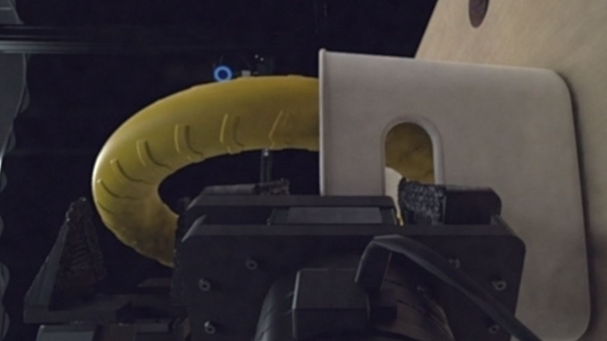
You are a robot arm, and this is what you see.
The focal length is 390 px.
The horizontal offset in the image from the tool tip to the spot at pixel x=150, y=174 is eleven centimetres to the left.
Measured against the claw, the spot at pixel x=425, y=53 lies right.
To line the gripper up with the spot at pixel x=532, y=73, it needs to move eleven centimetres to the right.
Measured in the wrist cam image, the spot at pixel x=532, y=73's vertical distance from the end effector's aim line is six centimetres up.
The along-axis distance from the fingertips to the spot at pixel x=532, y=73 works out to three centimetres.
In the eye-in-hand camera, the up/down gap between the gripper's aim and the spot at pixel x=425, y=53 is five centimetres up.
